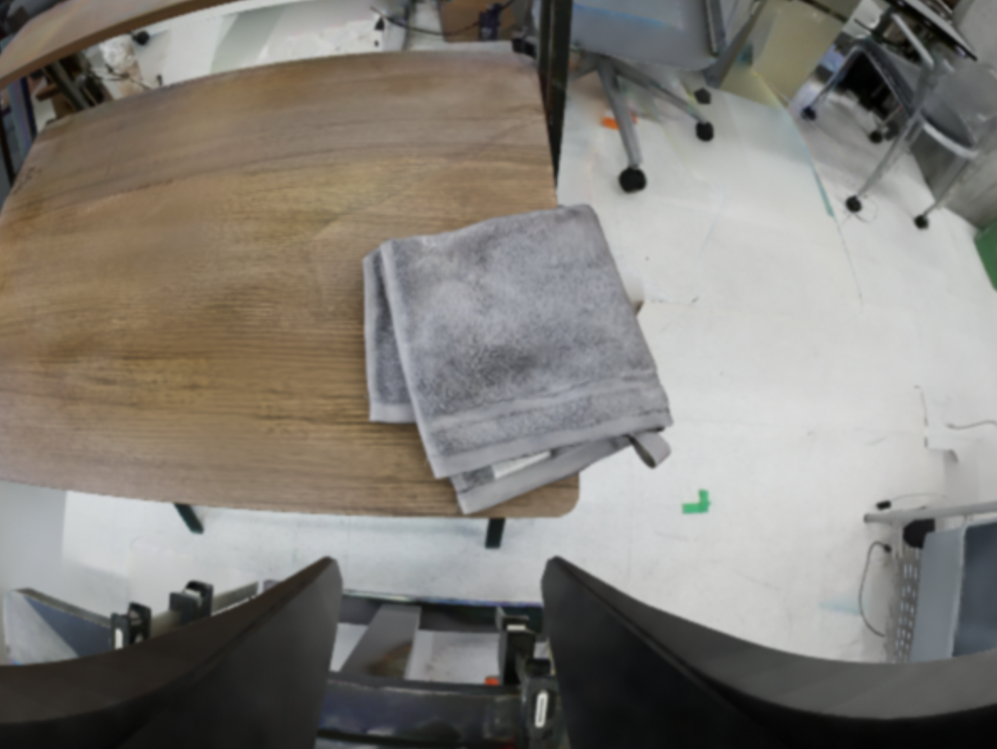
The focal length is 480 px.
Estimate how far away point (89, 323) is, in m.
0.337
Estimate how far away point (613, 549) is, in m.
0.966
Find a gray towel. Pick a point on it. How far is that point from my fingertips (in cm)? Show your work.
Where the fingertips would meet: at (442, 571), depth ≈ 10.6 cm
Gray towel: at (506, 377), depth ≈ 29.8 cm
Ahead = object depth - fingertip depth = 29.8 - 10.6 = 19.2 cm
Right of the fingertips ≈ 4.1 cm
Down from the fingertips ≈ -5.6 cm
Total distance = √(ahead² + right² + down²) = √(19.2² + 4.1² + (-5.6)²) = 20.4 cm
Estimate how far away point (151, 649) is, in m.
0.045
